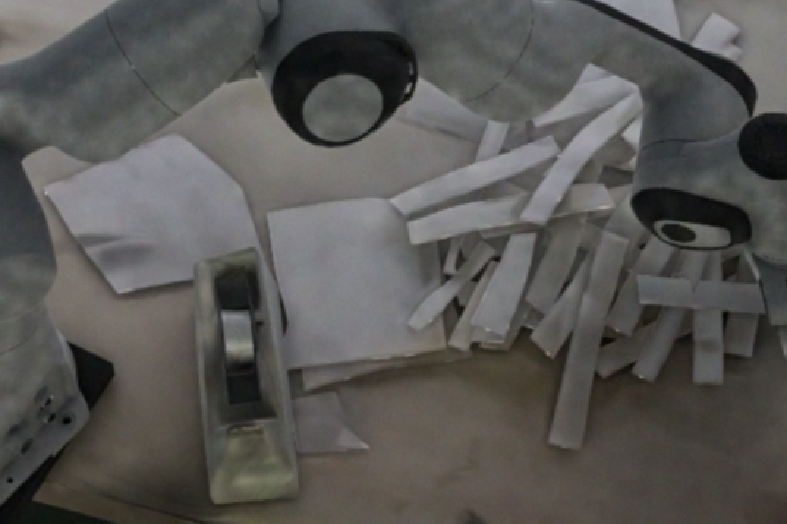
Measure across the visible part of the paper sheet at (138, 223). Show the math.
Actual span: about 16.3 cm
Opposite edges: (81, 247), (238, 184)
Apparent span = sqrt((238 - 81)^2 + (247 - 184)^2) = 169 px
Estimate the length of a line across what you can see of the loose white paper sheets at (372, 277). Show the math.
Actual span: about 15.2 cm
Opposite edges: (280, 289), (439, 270)
Apparent span = sqrt((439 - 280)^2 + (289 - 270)^2) = 160 px
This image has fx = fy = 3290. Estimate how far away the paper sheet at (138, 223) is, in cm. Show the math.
Depth = focal length * actual span / apparent span = 3290 * 16.3 / 169 = 317.3 cm
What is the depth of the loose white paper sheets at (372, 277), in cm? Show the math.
Depth = focal length * actual span / apparent span = 3290 * 15.2 / 160 = 312.6 cm
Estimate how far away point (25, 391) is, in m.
2.945
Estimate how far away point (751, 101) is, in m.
2.984
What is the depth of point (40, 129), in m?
2.726
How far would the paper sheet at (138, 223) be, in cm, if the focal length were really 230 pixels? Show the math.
Depth = focal length * actual span / apparent span = 230 * 16.3 / 169 = 22.2 cm
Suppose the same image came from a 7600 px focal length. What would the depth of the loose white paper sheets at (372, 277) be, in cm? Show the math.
Depth = focal length * actual span / apparent span = 7600 * 15.2 / 160 = 722.0 cm
